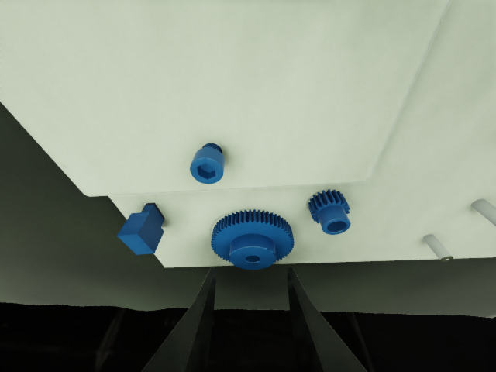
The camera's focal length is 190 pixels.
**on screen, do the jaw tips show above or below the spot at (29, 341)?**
above

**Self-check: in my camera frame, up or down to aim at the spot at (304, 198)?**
up

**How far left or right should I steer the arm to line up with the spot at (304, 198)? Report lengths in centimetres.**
right 3.4

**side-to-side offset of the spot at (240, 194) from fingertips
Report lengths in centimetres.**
left 0.7

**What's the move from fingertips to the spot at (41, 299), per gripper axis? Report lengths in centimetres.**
left 29.1, down 13.2, forward 8.8

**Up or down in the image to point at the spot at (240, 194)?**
up

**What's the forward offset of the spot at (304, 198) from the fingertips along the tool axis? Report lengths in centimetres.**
0.6

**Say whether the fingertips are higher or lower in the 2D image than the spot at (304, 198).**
lower

